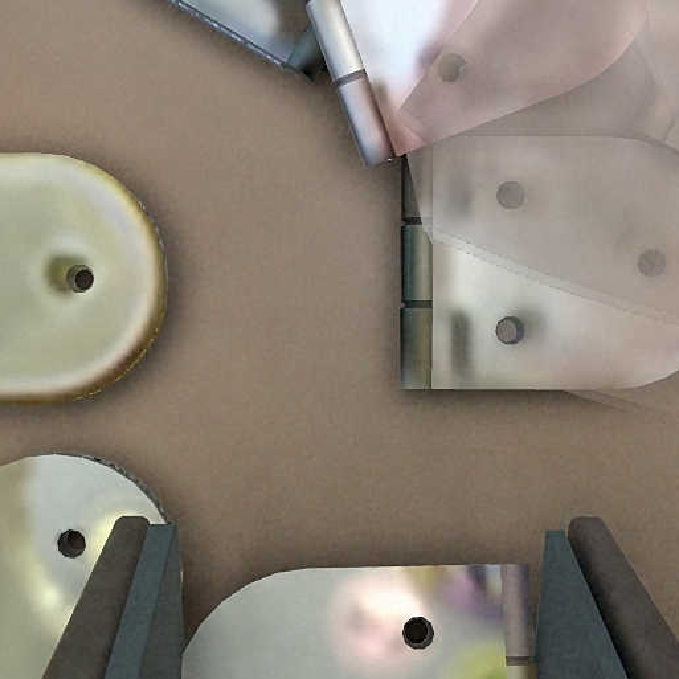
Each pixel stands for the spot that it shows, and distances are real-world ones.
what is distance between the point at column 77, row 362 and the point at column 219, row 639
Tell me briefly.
About 39 mm, straight-line.

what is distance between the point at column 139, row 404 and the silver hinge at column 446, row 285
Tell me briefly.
About 44 mm, straight-line.

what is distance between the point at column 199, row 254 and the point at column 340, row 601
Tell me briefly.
About 49 mm, straight-line.

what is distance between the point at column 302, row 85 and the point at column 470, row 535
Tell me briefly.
About 65 mm, straight-line.

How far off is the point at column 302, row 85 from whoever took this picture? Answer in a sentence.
I'd estimate 129 mm.

